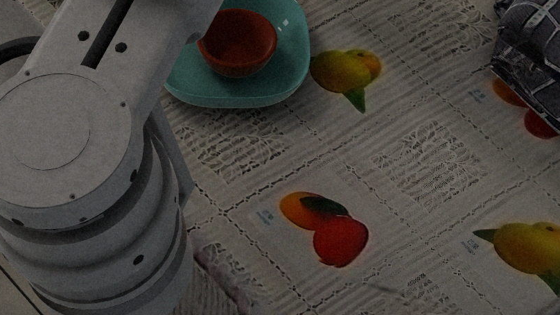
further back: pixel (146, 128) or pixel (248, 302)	pixel (248, 302)
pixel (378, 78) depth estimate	2.3 m
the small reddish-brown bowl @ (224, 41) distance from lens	2.3 m
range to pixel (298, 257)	2.1 m
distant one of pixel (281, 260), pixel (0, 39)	pixel (281, 260)
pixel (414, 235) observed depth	2.2 m
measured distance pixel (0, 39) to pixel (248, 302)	0.6 m
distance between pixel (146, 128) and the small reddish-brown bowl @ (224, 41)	0.8 m
